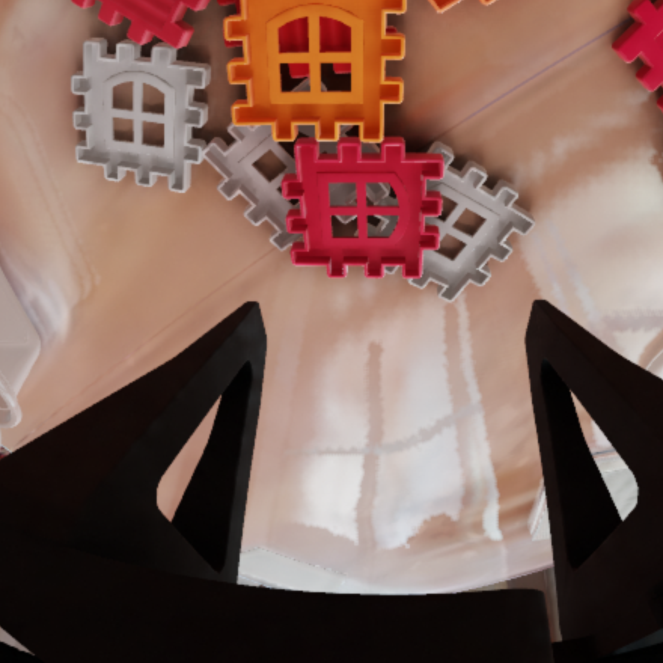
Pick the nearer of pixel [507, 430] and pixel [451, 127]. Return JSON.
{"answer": "pixel [451, 127]"}

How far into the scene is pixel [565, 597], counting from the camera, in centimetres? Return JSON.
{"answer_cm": 8.6}

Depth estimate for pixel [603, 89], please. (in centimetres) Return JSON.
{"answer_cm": 12.9}

